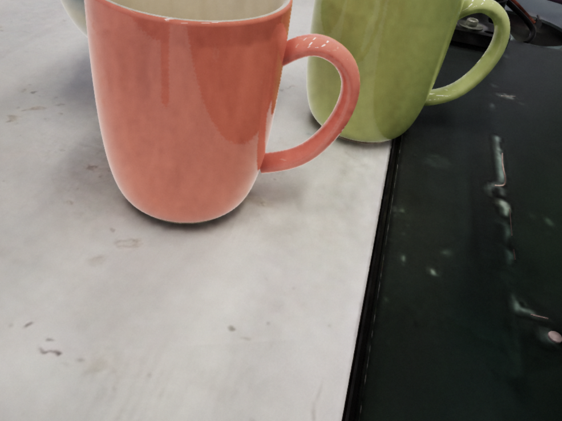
**Where along the depth axis is the pink mug at (x=202, y=158), counting from the camera? Round it. Say it as you would aloud.**
Twenty-three centimetres

**which of the point at (x=503, y=35) and the point at (x=242, y=92) does the camera see from farther away**
The point at (x=503, y=35)

**Please report the distance between the lens and the point at (x=113, y=327). Round it. Say it as you would aloud.**
Twenty-one centimetres

**Of the two, the point at (x=420, y=326) and the point at (x=459, y=201), which is closest to the camera?**
The point at (x=420, y=326)

